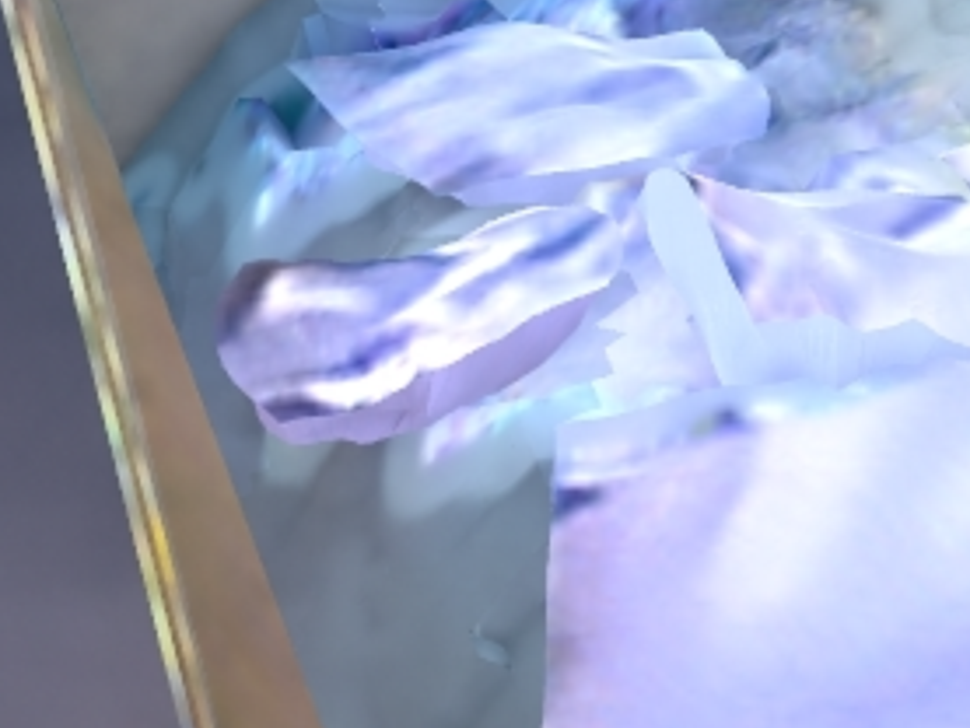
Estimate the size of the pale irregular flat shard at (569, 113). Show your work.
True size ~ 15.3 cm
Endpoints: (329, 113), (769, 113)
Size in pixels = 769 - 329 = 440 px
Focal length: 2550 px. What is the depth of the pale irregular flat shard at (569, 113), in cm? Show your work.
Depth = focal length * true size / size in pixels = 2550 * 15.3 / 440 = 88.7 cm
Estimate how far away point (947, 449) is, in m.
0.708
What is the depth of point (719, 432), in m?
0.720
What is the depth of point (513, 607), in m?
0.796
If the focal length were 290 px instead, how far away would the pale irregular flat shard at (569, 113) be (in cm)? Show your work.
Depth = focal length * true size / size in pixels = 290 * 15.3 / 440 = 10.1 cm
